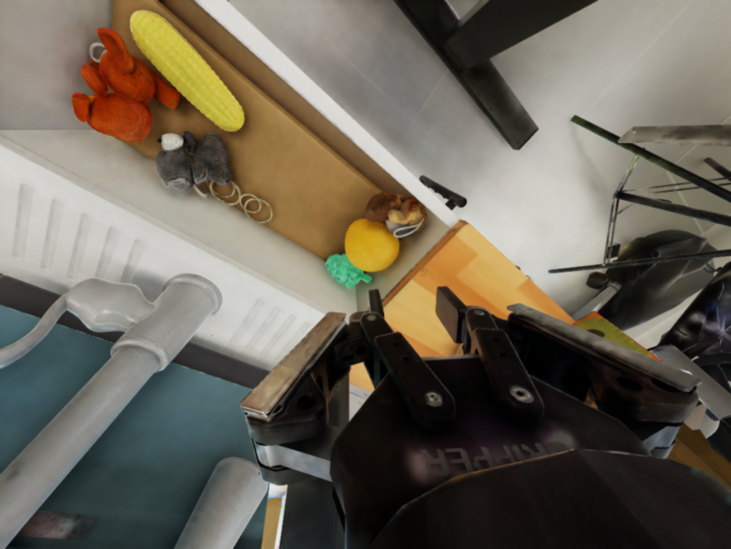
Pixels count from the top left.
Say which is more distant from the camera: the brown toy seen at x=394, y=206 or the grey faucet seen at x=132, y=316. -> The brown toy
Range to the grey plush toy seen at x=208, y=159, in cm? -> Roughly 24.0 cm
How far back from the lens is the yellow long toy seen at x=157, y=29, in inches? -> Roughly 7.1 in
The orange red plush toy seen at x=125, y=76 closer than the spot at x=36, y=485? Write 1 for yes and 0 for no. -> 0
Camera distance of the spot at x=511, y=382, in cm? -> Roughly 7.3 cm
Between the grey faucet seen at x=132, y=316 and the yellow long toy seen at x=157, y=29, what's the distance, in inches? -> Roughly 8.5 in
